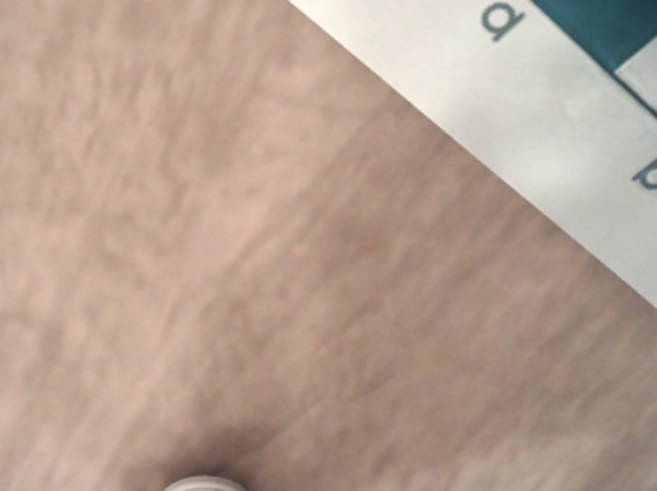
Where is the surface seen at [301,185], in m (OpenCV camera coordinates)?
(-0.004, -0.010, 0.173)

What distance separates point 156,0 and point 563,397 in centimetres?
10.6

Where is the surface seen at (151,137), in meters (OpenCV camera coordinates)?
(-0.027, -0.017, 0.166)

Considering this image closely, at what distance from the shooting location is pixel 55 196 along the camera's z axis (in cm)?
17.1

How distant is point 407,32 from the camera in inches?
6.08

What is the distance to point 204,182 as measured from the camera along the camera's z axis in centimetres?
17.1

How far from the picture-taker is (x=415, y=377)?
199 millimetres

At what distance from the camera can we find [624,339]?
19.6cm

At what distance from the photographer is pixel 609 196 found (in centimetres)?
17.3

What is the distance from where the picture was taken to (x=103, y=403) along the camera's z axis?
0.654 feet

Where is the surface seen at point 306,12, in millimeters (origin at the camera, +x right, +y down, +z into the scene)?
(-3, -33, 152)

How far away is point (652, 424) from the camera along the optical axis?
0.209 meters

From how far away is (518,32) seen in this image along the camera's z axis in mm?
155

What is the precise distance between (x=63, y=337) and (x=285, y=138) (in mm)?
57

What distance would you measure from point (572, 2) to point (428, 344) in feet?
0.223
